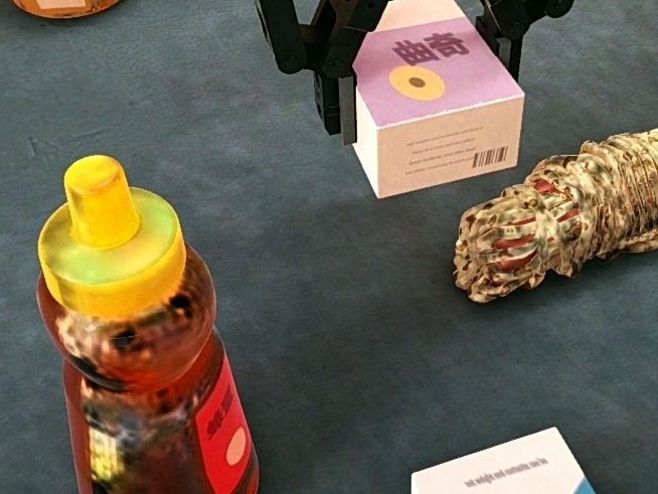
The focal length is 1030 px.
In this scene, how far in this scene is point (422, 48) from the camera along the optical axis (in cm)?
42.8

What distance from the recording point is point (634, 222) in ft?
1.524

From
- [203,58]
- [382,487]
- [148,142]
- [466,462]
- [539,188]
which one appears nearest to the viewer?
[466,462]

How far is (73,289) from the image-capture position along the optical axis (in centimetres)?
29.9

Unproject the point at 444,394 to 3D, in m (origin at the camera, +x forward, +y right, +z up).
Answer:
(0.434, 0.048, -0.062)

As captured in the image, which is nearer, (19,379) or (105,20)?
(19,379)

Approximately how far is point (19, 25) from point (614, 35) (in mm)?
366

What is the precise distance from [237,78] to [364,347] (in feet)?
0.696

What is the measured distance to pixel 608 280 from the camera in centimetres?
47.5

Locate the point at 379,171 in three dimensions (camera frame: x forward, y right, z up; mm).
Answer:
(410, 20, 30)

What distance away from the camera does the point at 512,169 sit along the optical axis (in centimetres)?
53.0

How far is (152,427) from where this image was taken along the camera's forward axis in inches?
13.26

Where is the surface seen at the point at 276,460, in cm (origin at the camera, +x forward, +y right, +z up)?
(41.5, -2.1, -8.6)

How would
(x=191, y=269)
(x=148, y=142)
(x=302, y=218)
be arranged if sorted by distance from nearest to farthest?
(x=191, y=269) → (x=302, y=218) → (x=148, y=142)

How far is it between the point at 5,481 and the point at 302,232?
18.0cm

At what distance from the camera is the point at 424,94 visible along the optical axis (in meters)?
0.407

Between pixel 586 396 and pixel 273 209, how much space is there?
0.589ft

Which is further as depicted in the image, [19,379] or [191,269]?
[19,379]

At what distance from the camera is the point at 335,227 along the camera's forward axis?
506 millimetres

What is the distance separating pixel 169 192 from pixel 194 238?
3.8 centimetres

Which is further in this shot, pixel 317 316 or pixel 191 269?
pixel 317 316

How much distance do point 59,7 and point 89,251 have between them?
38.1 cm

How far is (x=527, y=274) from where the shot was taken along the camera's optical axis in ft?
1.485
